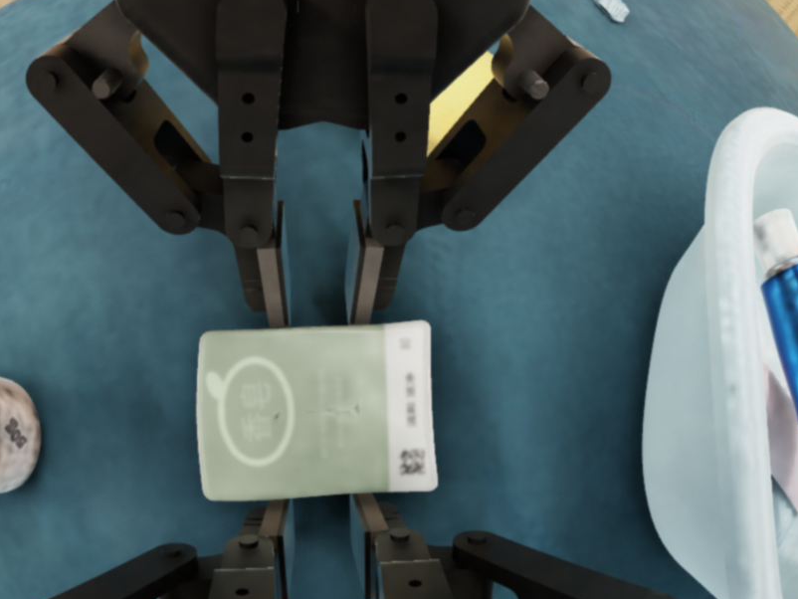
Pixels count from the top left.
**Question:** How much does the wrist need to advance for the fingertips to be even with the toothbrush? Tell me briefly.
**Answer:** Approx. 8.3 centimetres.

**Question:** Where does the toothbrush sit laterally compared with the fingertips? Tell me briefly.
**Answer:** Estimate: 21.3 centimetres right.

